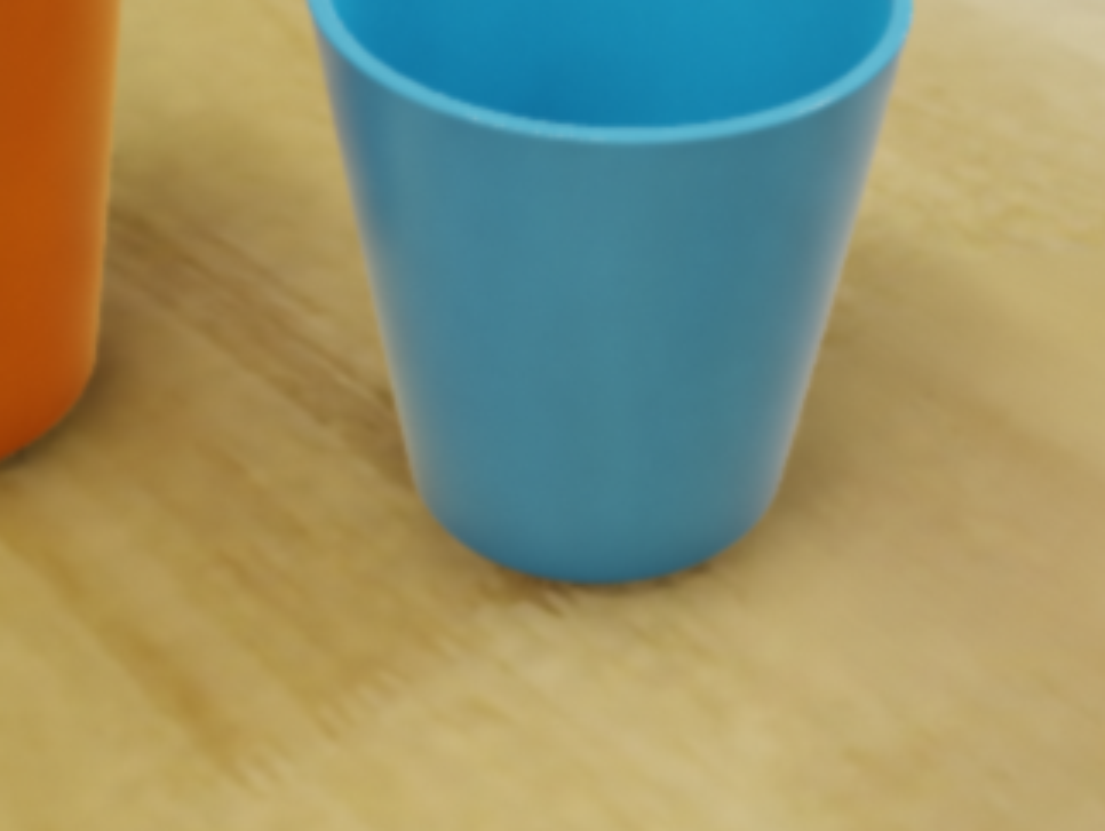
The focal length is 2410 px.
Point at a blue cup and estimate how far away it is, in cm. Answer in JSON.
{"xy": [725, 32], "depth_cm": 34.9}
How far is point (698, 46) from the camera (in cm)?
35.1
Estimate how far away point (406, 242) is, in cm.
30.1
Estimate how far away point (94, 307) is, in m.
0.35
